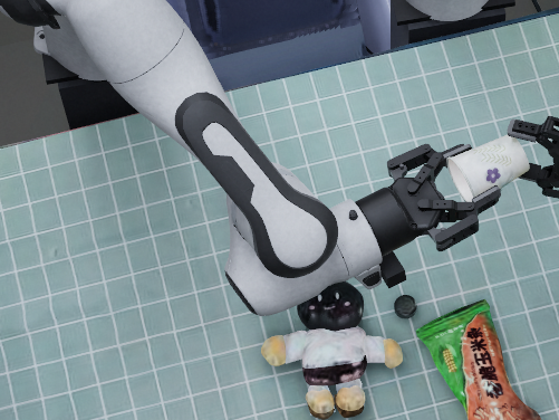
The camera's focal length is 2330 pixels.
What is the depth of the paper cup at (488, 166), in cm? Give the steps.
True size ≈ 5.3 cm
Edges: (479, 146), (497, 185)
Size in the image = sqrt((497 - 479)^2 + (185 - 146)^2) = 43 px
Depth = focal length * true size / size in the image = 2330 * 5.3 / 43 = 287.2 cm
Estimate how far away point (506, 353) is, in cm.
310.1
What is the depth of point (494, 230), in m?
3.171
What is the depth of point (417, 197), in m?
2.858
